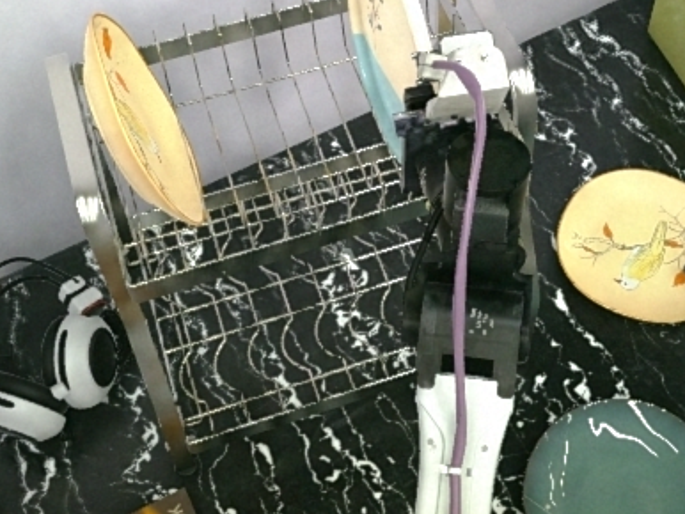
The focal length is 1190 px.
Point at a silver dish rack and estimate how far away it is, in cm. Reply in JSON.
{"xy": [82, 137], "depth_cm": 99.9}
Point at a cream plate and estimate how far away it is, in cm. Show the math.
Location: (121, 105)
Edges: (88, 24), (187, 222)
Size in the image = sqrt((187 - 88)^2 + (222 - 24)^2) = 221 px
Actual size ≈ 17.9 cm
Depth = focal length * actual size / size in the image = 1190 * 17.9 / 221 = 96.4 cm
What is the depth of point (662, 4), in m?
1.54
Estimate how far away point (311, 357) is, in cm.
132.6
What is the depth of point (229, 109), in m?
1.41
